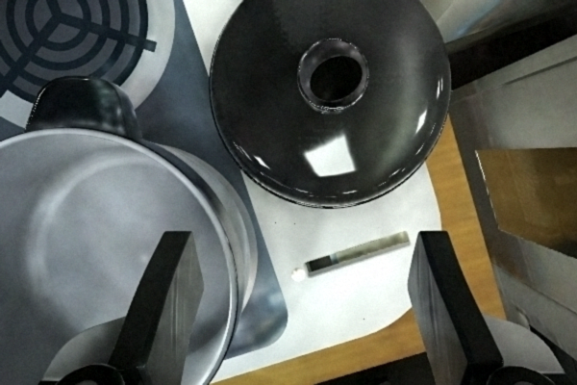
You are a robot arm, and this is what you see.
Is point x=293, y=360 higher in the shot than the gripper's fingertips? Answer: No.
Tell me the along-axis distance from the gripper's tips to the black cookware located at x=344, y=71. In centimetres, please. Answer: About 8.2cm.
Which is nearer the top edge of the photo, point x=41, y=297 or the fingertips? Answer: The fingertips.
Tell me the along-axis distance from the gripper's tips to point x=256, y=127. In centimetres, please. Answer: About 8.7cm.
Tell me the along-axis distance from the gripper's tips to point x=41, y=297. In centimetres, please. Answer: About 5.9cm.
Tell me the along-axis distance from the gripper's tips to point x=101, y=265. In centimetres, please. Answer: About 6.9cm.
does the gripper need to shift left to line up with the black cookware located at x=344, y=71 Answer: No.
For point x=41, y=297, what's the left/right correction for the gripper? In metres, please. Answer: Left: 0.139m.
